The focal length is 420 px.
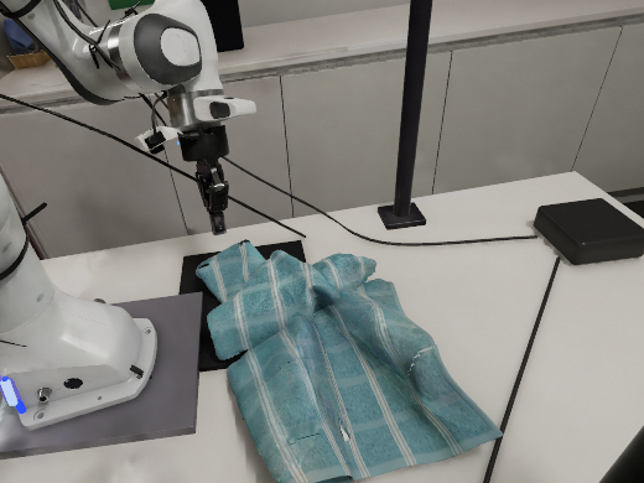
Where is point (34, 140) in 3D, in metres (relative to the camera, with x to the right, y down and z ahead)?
(-1.025, -0.358, 1.331)

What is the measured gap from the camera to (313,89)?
1.45 m

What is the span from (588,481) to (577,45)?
1549 millimetres

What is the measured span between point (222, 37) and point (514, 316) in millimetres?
1301

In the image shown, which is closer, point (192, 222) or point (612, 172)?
point (192, 222)

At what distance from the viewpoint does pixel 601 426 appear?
55.4cm

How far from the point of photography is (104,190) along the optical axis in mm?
1508

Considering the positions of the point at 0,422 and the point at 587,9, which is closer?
the point at 0,422

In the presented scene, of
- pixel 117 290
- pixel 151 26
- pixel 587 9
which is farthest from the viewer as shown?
pixel 587 9

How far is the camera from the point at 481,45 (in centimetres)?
151.3

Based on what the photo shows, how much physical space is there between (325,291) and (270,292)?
7.9cm

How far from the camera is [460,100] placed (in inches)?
63.23

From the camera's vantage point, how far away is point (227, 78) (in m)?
1.37

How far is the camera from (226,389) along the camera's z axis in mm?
584

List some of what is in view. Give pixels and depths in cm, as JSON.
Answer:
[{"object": "blue cloth", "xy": [382, 420], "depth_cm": 55.0}, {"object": "small computer", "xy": [592, 227], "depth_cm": 76.8}]

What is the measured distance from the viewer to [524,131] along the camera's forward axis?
1753 mm

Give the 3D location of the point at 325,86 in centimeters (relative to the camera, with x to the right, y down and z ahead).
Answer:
(0.0, -54.9, 145.4)

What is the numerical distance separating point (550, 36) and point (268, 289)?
1490 millimetres
